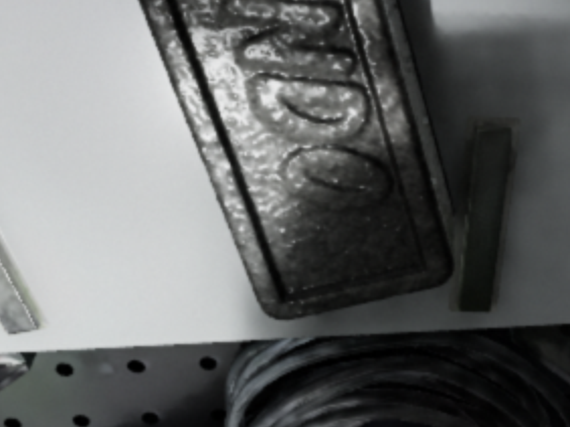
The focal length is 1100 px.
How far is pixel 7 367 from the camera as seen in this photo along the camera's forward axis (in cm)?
38.6

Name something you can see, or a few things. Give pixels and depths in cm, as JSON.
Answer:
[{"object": "dark grey block", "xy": [281, 126], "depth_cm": 25.3}]

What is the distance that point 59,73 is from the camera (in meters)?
0.283

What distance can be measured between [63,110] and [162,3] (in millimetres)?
61

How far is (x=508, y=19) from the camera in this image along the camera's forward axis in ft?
0.864

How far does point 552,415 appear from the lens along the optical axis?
39.4cm

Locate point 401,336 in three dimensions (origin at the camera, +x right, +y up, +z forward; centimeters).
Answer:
(3.8, -4.0, 35.6)

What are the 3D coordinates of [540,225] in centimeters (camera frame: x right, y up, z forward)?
(6.9, -0.3, 29.3)

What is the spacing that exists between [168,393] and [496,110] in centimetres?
18.2

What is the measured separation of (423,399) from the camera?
0.378m

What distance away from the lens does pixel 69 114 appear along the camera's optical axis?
0.947 feet

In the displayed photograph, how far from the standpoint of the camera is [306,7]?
237mm

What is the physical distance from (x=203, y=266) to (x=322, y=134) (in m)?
0.073

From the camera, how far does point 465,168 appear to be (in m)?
0.286
